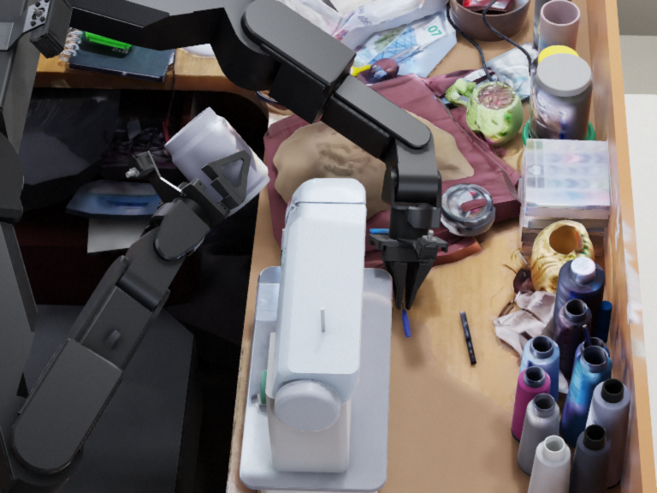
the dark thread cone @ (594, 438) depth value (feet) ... 8
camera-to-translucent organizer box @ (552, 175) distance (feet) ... 9
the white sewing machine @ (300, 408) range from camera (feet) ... 7
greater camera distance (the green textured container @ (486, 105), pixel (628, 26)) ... pixel (628, 26)
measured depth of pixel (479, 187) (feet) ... 9
